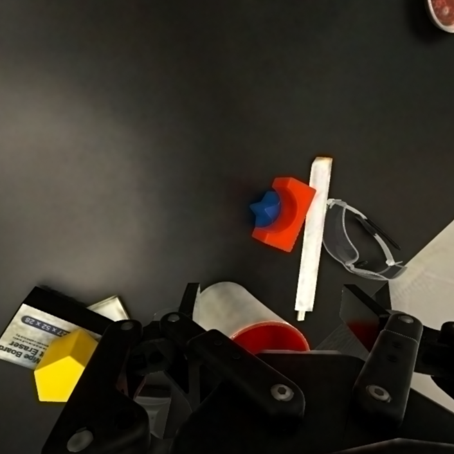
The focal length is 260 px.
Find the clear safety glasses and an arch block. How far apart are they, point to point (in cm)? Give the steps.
Clear safety glasses: at (347, 253), depth ≈ 30.4 cm
Arch block: at (286, 233), depth ≈ 23.4 cm
Offset across the image ≈ 9.0 cm
Depth offset = 30.4 - 23.4 = 7.0 cm
Total distance = sqrt(offset across the image^2 + depth offset^2) = sqrt(9.0^2 + 7.0^2) = 11.4 cm
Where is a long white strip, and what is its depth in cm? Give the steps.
Position in the image: (316, 227)
Edges: (302, 320), (322, 157)
Span in pixels = sqrt((322 - 302)^2 + (320 - 157)^2) = 164 px
Actual span ≈ 20.1 cm
Distance = focal length * actual span / span in pixels = 260 * 20.1 / 164 = 31.9 cm
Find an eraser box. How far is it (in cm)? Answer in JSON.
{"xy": [47, 308], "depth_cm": 22.8}
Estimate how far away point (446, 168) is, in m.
0.36
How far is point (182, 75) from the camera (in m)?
0.25
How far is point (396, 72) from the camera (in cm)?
31.1
